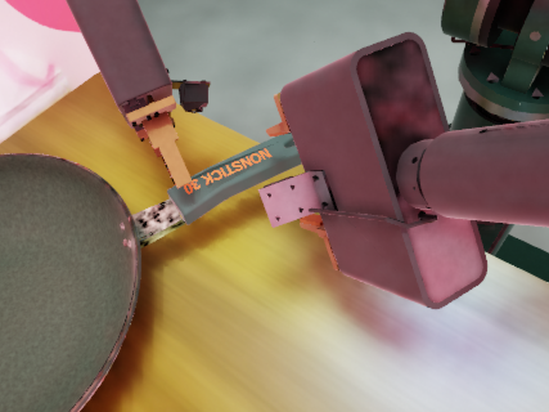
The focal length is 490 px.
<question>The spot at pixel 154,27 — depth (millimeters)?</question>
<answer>1946 mm</answer>
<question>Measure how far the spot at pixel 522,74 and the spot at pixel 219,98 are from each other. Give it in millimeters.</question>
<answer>1341 mm</answer>
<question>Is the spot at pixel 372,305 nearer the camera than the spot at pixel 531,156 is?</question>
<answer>Nope</answer>
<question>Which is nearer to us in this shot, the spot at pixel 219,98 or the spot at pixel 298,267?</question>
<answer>The spot at pixel 298,267</answer>
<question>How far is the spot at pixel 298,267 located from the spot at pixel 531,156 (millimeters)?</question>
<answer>314 mm</answer>
